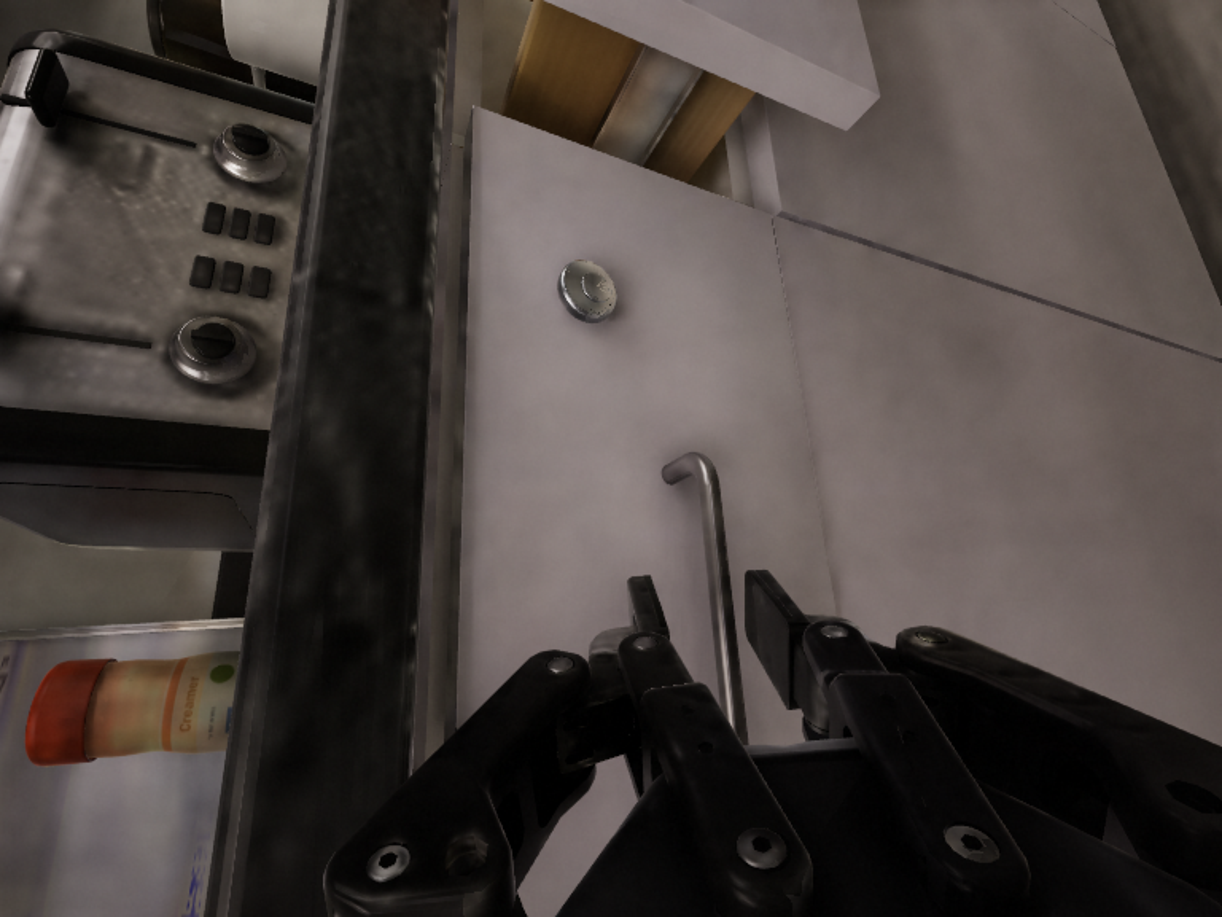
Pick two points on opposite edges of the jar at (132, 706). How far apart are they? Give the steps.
Real size ≈ 7.0 cm
Opposite edges: (130, 660), (135, 754)
Apparent size = √((135 − 130)² + (754 − 660)²) = 94 px
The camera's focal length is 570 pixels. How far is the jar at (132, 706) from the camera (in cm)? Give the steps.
Depth = focal length × real size / apparent size = 570 × 7.0 / 94 = 42.4 cm
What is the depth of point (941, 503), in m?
0.284
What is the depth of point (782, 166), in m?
0.307
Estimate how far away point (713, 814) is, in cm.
7.2
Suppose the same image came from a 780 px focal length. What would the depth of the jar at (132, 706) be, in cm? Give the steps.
Depth = focal length × real size / apparent size = 780 × 7.0 / 94 = 58.1 cm
